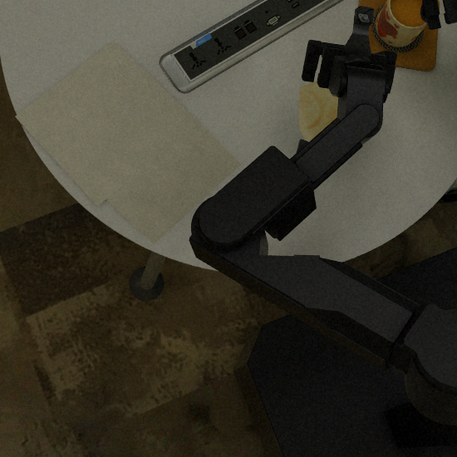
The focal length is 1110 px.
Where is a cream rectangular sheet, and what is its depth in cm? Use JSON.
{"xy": [146, 166], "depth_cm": 188.6}
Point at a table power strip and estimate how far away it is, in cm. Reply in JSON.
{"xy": [207, 63], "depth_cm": 195.3}
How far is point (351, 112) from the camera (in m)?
1.626
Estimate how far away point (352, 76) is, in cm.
165.0
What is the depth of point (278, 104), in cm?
196.4
